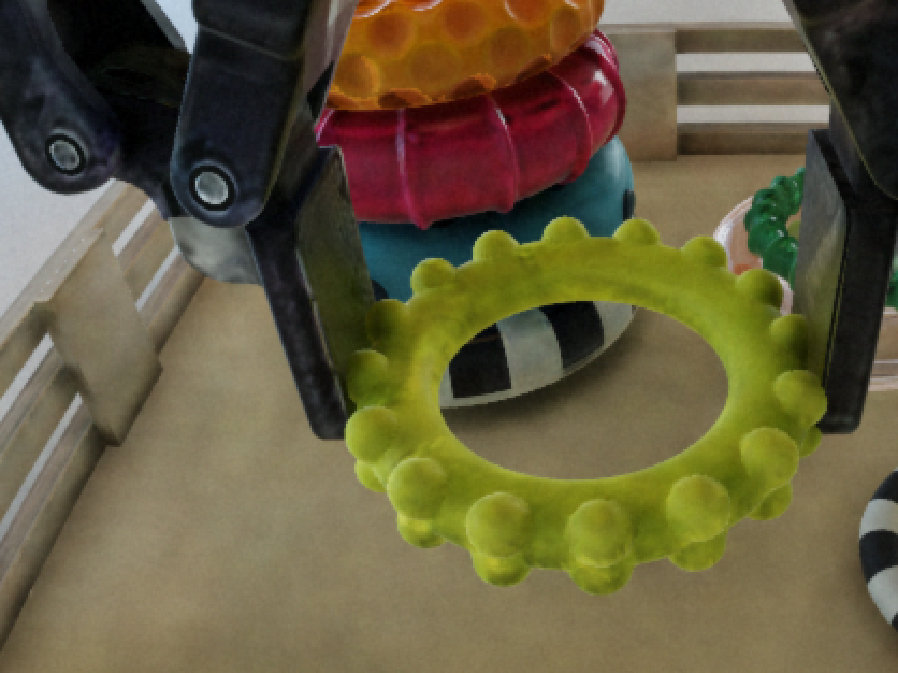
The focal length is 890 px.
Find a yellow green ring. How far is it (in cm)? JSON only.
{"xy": [437, 325], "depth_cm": 12.9}
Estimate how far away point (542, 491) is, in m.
0.10
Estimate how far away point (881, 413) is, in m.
0.21
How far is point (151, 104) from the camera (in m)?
0.10
